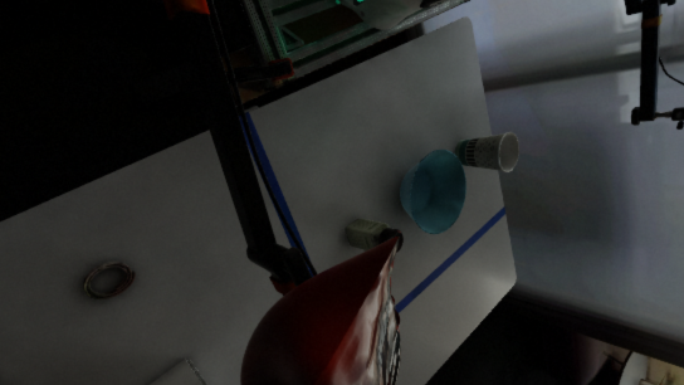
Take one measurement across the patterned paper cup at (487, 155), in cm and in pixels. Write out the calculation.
True size ≈ 7.0 cm
Endpoints: (487, 136), (487, 168)
Size in the image = 168 - 136 = 32 px
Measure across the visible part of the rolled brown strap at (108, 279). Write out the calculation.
True size ≈ 4.6 cm
Endpoints: (100, 264), (116, 295)
Size in the image = √((116 - 100)² + (295 - 264)²) = 35 px
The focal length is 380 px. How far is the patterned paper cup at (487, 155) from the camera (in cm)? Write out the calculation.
Distance = focal length × true size / size in the image = 380 × 7.0 / 32 = 83.1 cm
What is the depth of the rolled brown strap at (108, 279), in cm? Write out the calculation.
Distance = focal length × true size / size in the image = 380 × 4.6 / 35 = 49.9 cm
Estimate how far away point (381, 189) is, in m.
0.764
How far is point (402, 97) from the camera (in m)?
0.766
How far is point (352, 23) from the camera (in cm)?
66.4
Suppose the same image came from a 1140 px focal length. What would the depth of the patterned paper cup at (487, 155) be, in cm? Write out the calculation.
Distance = focal length × true size / size in the image = 1140 × 7.0 / 32 = 249.4 cm
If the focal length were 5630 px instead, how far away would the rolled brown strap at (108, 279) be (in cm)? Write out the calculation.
Distance = focal length × true size / size in the image = 5630 × 4.6 / 35 = 739.9 cm
